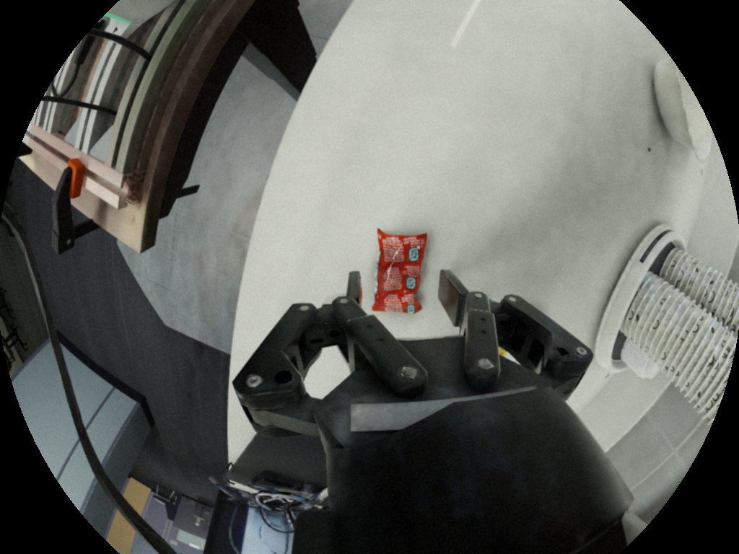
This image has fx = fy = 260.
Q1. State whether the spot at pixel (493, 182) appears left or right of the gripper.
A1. Right.

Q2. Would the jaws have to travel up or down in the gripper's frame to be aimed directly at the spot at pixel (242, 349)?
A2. Down.

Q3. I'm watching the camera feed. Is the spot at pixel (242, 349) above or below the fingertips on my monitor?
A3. Below.

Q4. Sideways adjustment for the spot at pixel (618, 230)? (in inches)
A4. Right by 10 in.

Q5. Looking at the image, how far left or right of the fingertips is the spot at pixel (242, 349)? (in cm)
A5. Left by 14 cm.

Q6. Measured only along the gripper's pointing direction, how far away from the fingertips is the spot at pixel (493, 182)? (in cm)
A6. 2 cm.

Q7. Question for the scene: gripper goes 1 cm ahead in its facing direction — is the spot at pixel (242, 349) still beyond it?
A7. Yes.

